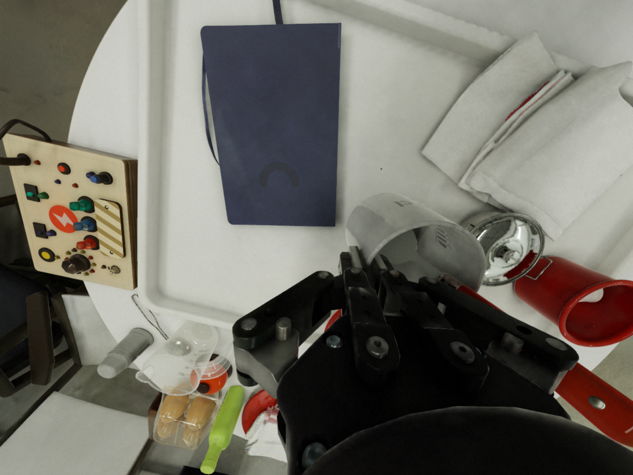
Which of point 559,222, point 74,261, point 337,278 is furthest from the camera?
point 74,261

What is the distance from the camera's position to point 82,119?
0.928 feet

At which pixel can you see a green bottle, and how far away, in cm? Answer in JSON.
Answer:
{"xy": [234, 398], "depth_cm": 41.3}

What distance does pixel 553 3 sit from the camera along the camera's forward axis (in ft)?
0.742

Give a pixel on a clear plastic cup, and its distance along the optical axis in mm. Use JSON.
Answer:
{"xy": [184, 376], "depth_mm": 352}

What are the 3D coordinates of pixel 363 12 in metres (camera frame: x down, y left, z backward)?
(-0.227, -0.048, -0.221)

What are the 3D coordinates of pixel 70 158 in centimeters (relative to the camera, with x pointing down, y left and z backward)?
(-9.8, 30.4, -27.1)

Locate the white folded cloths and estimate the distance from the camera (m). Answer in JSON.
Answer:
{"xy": [486, 136], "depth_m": 0.263}

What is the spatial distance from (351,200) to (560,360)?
0.801 feet

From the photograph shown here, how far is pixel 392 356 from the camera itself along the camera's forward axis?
0.212 feet

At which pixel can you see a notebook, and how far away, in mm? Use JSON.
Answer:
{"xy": [286, 114], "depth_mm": 248}

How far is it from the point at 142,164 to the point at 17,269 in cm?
154.6

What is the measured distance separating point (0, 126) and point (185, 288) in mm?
1489

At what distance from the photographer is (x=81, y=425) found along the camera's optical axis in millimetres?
821

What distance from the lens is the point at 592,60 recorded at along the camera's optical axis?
9.47 inches

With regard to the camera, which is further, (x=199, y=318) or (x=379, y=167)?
(x=199, y=318)

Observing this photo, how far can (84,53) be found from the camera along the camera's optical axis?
880 millimetres

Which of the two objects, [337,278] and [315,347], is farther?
[337,278]

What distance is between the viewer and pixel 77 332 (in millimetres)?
834

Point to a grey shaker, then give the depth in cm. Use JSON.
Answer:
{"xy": [119, 353], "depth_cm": 35.2}

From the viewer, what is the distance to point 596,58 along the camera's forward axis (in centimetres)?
24.0

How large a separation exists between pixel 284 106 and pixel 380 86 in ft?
0.372
